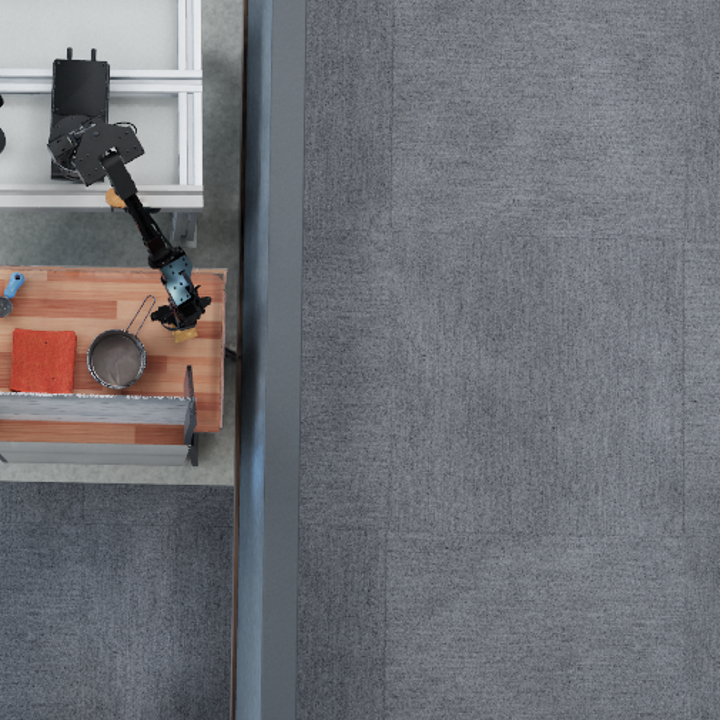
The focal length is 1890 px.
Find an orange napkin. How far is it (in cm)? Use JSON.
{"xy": [53, 357], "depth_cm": 316.5}
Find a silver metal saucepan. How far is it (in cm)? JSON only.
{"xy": [124, 358], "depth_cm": 317.9}
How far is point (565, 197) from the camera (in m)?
3.84
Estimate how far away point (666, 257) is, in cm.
384.2
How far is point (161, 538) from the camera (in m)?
3.72
